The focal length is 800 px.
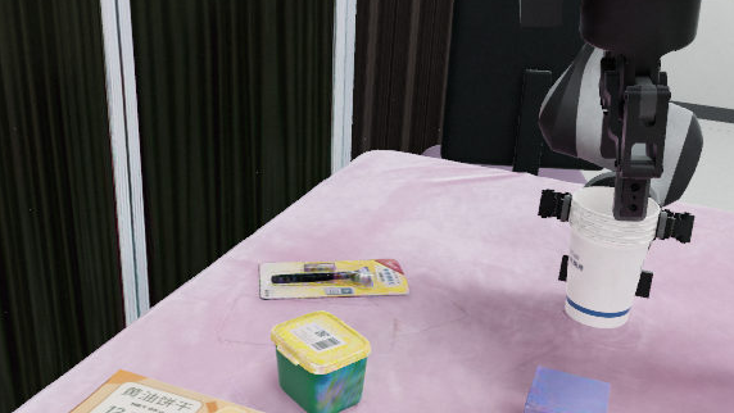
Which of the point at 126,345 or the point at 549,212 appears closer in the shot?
the point at 549,212

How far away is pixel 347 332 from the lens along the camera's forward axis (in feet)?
2.595

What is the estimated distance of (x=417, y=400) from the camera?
0.801 meters

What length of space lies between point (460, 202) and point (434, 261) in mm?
225

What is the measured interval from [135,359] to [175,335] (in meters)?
0.058

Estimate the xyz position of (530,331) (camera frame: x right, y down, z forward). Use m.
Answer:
(0.193, 0.147, 0.933)

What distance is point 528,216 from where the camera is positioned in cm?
125.2

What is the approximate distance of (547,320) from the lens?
95.9 cm

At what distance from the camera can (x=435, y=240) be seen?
1152mm

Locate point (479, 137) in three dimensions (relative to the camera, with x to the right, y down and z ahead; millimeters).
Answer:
(260, -159, 1837)

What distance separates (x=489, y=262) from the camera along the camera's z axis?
1.095 metres

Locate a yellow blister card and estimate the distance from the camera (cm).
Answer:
(381,282), 102.0 cm

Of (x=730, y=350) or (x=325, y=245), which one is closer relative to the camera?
(x=730, y=350)

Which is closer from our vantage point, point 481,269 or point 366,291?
point 366,291

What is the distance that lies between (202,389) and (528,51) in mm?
1207

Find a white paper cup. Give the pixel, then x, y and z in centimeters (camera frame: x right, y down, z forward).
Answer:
[601, 287], at (19.5, 6.8, 65.6)

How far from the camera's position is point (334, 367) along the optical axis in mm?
743

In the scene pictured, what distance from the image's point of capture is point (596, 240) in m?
0.639

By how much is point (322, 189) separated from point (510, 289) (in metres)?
0.410
